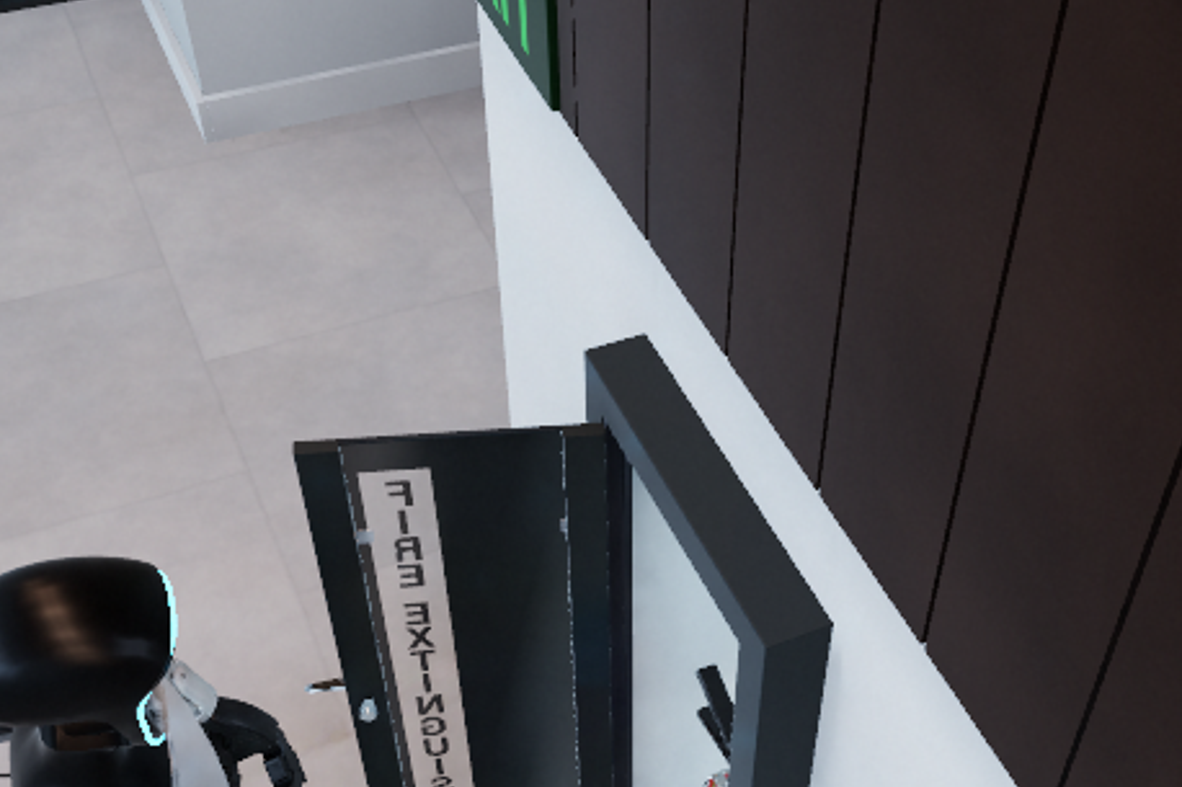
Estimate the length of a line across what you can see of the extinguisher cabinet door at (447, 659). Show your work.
Actual size ≈ 21.7 cm
Edge pixels: (340, 665), (608, 651)
Apparent size = √((608 - 340)² + (665 - 651)²) = 268 px
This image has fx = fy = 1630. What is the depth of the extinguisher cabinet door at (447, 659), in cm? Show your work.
Depth = focal length · actual size / apparent size = 1630 · 21.7 / 268 = 132.0 cm
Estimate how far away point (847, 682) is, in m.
1.040
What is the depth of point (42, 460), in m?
2.833
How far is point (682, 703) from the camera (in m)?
1.521
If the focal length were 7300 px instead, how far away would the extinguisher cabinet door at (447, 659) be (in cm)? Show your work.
Depth = focal length · actual size / apparent size = 7300 · 21.7 / 268 = 591.1 cm
